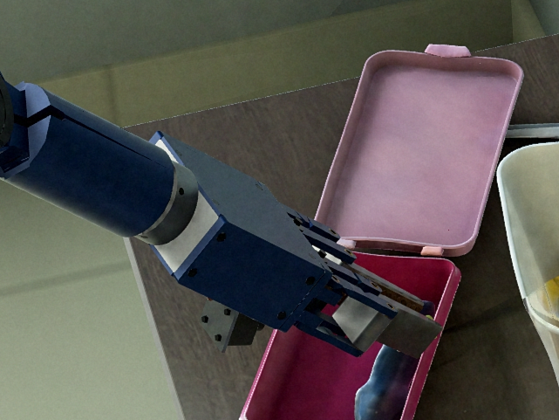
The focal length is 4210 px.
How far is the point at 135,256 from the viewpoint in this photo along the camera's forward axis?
236.4 centimetres

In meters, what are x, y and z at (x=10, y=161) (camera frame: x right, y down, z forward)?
(-0.127, -0.023, 1.997)

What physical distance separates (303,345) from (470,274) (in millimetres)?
110

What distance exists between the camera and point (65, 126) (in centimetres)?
199.9

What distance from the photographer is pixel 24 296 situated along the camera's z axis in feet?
11.60

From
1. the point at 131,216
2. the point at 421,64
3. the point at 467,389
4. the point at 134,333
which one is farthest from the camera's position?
the point at 134,333

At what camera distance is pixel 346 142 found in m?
2.39

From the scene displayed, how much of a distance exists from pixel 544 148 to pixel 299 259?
0.758ft

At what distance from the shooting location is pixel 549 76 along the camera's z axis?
2.46 meters

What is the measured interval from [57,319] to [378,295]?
1375 millimetres

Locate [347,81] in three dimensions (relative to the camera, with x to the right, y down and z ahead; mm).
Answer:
(40, -75, 2474)

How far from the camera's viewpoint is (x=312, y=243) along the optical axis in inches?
84.81

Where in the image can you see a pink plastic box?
[379, 182]

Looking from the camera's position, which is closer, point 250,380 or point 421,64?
point 250,380

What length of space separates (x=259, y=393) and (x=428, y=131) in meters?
0.25

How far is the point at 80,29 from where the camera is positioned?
11.922ft

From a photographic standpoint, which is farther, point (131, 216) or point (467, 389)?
point (467, 389)

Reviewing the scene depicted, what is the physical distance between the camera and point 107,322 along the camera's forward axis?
3500 mm
